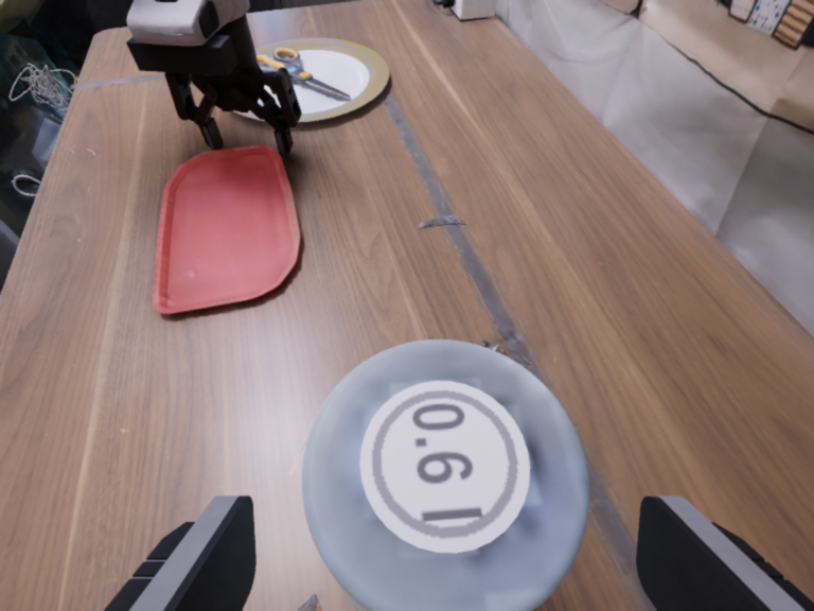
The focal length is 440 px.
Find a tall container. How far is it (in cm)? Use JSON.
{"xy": [471, 522], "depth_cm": 9.5}
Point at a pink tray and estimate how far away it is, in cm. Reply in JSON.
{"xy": [240, 239], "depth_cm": 47.9}
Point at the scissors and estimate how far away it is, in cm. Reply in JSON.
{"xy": [299, 76], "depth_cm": 66.5}
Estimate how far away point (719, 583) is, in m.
0.072
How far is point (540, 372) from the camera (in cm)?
38.1
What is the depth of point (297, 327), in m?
0.412
